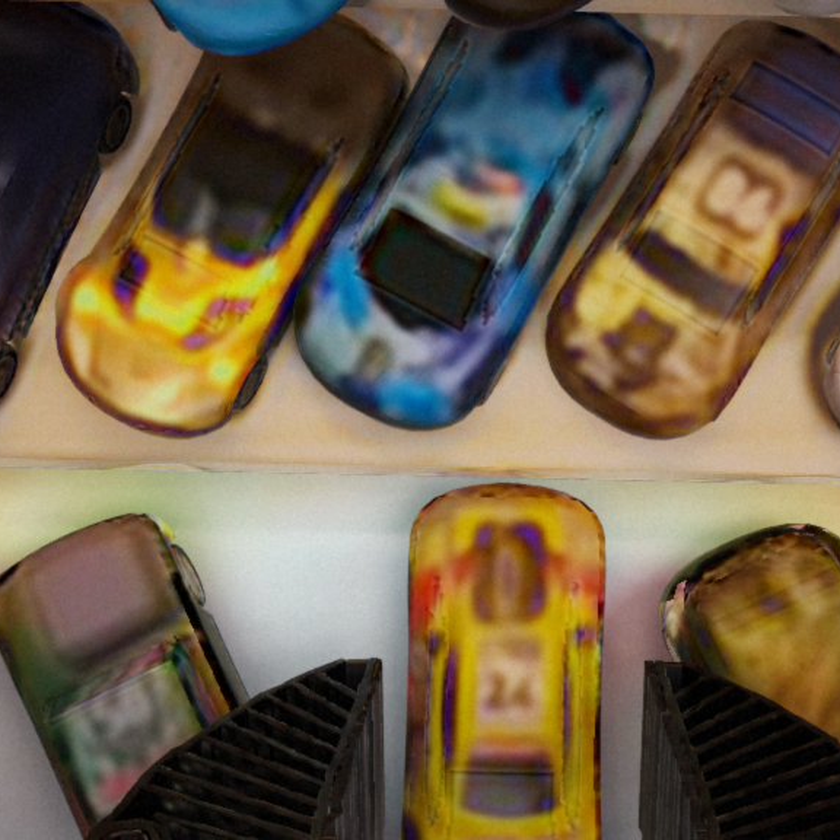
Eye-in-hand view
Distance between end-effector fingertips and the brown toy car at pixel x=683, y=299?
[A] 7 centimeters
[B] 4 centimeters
[A]
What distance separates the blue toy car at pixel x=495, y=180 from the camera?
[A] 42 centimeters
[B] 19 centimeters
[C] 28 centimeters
[B]
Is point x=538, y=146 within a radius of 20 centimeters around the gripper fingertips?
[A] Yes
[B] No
[A]
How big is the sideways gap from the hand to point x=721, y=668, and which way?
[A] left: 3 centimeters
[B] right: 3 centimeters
[B]
